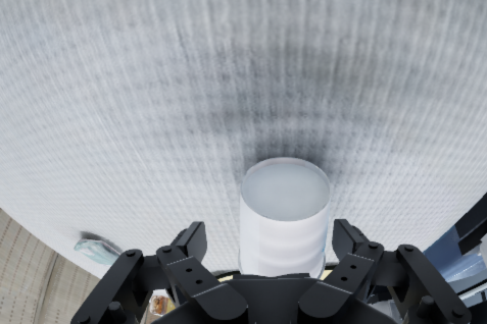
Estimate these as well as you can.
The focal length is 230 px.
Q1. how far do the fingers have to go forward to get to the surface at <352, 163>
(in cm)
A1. About 0.7 cm.

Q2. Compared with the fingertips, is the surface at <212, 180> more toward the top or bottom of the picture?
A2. Top.

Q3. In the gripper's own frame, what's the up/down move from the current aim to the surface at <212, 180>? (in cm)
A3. Up 3.0 cm.

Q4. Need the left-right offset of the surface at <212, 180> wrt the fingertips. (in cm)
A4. Left 4.1 cm.

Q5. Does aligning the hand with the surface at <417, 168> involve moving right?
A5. Yes.

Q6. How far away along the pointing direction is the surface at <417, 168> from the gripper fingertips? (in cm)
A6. About 0.8 cm.

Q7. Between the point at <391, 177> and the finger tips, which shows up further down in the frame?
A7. The finger tips.

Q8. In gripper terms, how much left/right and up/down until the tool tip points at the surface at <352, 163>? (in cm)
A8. Right 5.7 cm, up 4.6 cm.

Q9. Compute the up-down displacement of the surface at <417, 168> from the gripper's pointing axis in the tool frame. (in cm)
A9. Up 4.5 cm.

